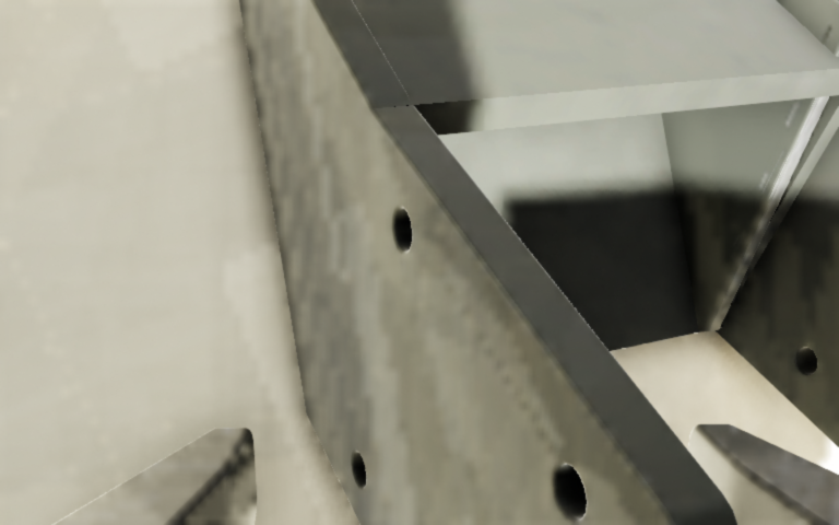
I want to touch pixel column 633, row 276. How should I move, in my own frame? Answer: right: 3.4 cm / up: 0.0 cm / forward: 6.9 cm
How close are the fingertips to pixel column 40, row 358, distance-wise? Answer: ~6.6 cm
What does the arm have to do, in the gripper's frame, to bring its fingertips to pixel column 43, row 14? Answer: left: 6.1 cm / up: 4.8 cm / forward: 4.9 cm
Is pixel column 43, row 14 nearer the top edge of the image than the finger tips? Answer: yes
